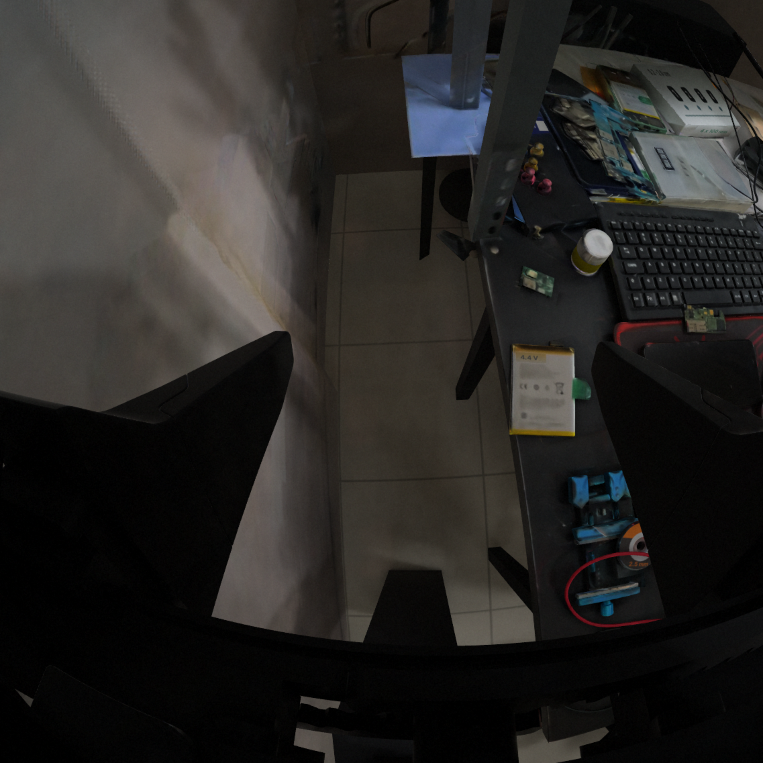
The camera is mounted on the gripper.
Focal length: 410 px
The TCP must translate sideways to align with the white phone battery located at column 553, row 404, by 11.4 centimetres to the right.
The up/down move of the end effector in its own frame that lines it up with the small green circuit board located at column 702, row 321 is 11.5 centimetres down.
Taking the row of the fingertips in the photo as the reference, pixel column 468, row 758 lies below it.
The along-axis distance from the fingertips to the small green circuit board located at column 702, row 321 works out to 26.0 centimetres.
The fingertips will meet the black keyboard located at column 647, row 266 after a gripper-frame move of 23.7 centimetres to the right, 7.1 centimetres down and 30.6 centimetres forward.
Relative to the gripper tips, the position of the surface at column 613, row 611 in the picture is lower.
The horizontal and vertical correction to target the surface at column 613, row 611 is 17.0 centimetres to the right and 31.9 centimetres down.
